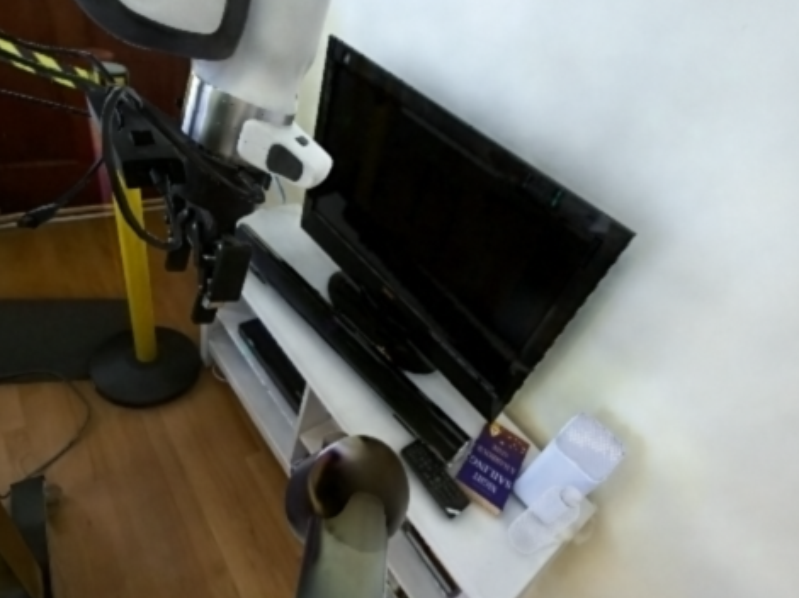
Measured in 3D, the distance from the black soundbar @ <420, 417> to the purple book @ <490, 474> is 183 millimeters.
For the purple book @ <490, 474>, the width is 104 millimeters.
